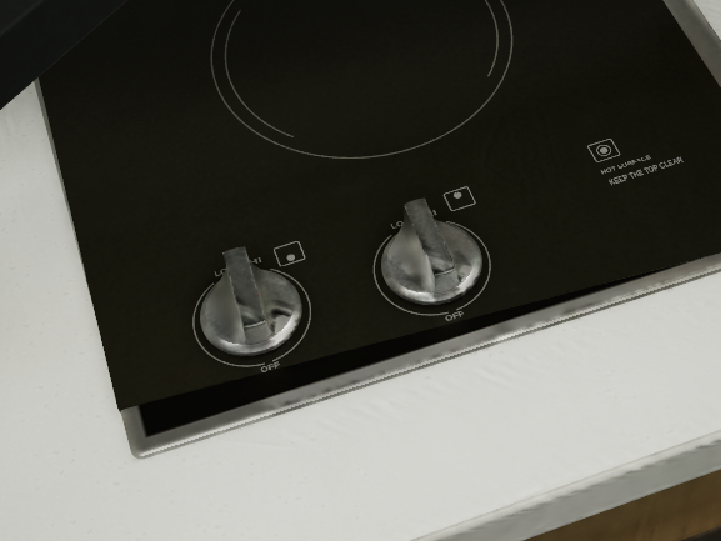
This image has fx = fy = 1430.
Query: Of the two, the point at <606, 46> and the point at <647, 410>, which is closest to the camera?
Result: point at <647, 410>
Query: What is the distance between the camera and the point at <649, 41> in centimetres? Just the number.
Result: 66.1
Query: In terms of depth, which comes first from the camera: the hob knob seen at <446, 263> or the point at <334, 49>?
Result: hob knob seen at <446, 263>
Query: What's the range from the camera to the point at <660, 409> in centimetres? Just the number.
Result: 55.4
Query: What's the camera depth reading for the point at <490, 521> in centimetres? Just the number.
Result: 53.5
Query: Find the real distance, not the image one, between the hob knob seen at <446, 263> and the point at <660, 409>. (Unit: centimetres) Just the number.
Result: 10.1
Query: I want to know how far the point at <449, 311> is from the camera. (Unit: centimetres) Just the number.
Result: 58.3
